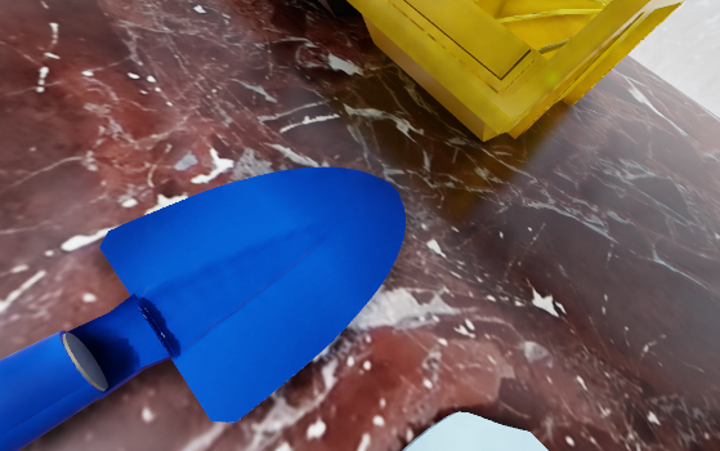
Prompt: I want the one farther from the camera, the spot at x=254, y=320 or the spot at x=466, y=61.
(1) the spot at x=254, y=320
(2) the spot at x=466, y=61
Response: 2

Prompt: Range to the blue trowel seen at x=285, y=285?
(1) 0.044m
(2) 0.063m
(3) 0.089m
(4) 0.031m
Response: 3

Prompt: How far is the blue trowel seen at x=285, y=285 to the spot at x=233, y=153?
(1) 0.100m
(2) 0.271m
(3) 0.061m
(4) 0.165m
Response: 3

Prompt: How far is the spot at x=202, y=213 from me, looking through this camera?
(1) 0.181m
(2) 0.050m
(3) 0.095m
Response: 3

